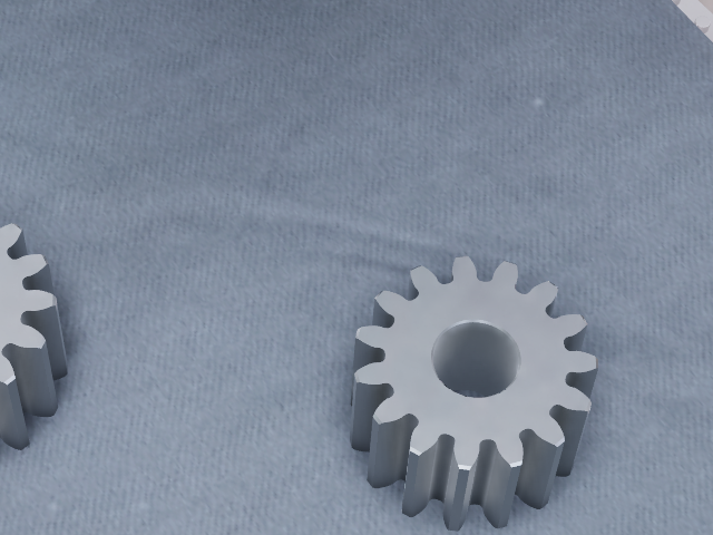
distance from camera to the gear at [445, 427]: 13 inches
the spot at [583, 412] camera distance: 14 inches
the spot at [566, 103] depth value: 16 inches
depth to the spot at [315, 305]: 15 inches
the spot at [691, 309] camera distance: 15 inches
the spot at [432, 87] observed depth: 16 inches
